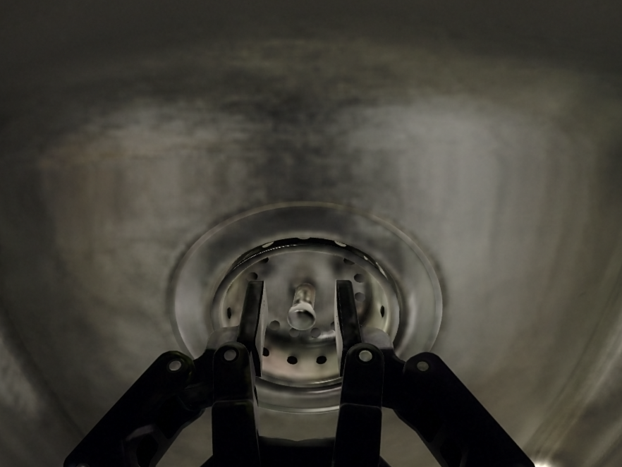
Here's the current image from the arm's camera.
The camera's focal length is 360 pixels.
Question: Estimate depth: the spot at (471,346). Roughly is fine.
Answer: approx. 15 cm

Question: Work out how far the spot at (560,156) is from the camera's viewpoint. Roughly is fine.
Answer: approx. 11 cm

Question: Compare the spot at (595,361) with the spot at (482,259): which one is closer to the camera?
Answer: the spot at (482,259)

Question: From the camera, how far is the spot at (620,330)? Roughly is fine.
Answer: approx. 15 cm

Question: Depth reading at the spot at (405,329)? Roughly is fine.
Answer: approx. 15 cm

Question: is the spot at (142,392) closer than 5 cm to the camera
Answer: no

